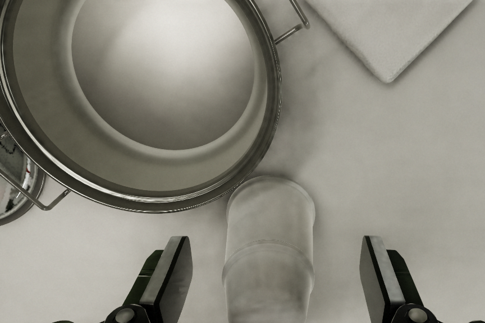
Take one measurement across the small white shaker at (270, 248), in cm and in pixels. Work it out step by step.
Physical size: about 3.6 cm
Edge pixels: (225, 248), (312, 249)
Apparent size = sqrt((312 - 225)^2 + (249 - 248)^2) = 87 px
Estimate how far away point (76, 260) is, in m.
0.204
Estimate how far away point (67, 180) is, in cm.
14.3
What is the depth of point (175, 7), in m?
0.150
